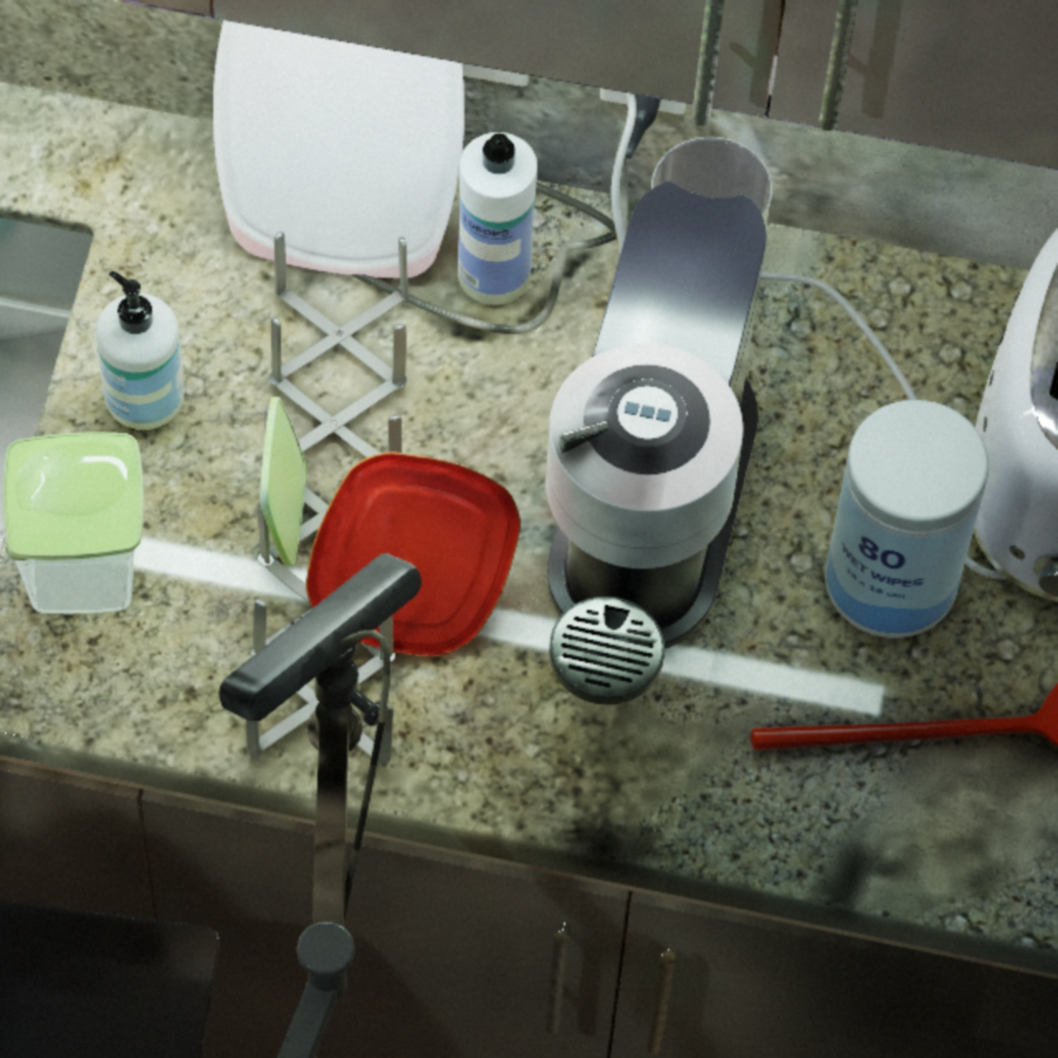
The width across the round slotted disc works out to 0.3 ft.
